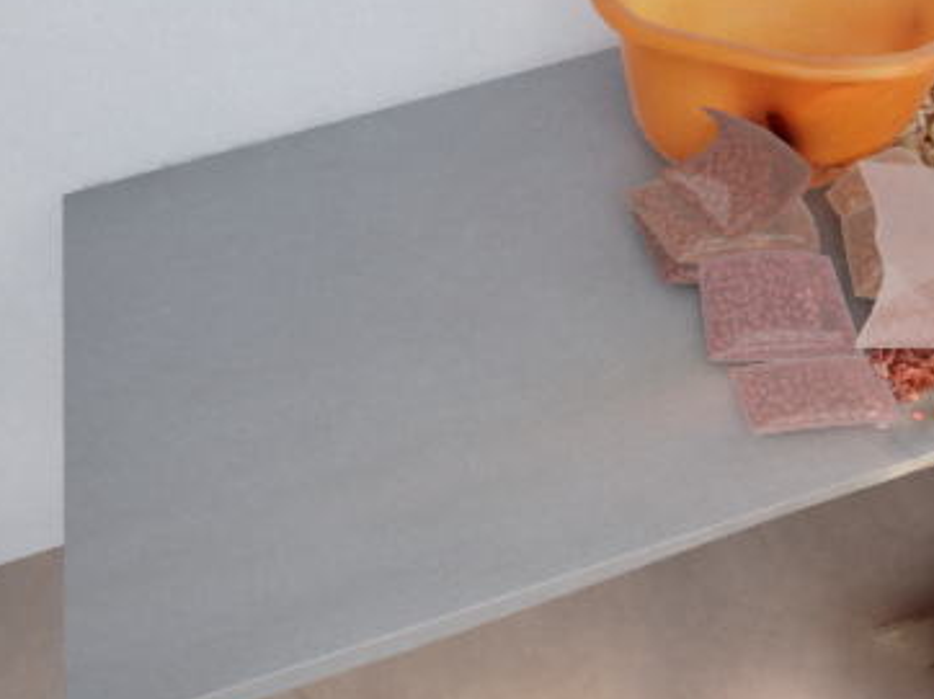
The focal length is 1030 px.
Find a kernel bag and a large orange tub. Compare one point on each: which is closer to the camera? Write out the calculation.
Kernel bag: pixel (814, 323), depth ~ 109.1 cm
Large orange tub: pixel (844, 47), depth ~ 141.7 cm
Comparison: 109.1 < 141.7
Closer to the camera: kernel bag
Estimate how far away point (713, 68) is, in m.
1.108
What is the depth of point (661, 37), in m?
1.082
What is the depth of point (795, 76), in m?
1.038
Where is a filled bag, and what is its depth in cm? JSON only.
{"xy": [770, 181], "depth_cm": 111.8}
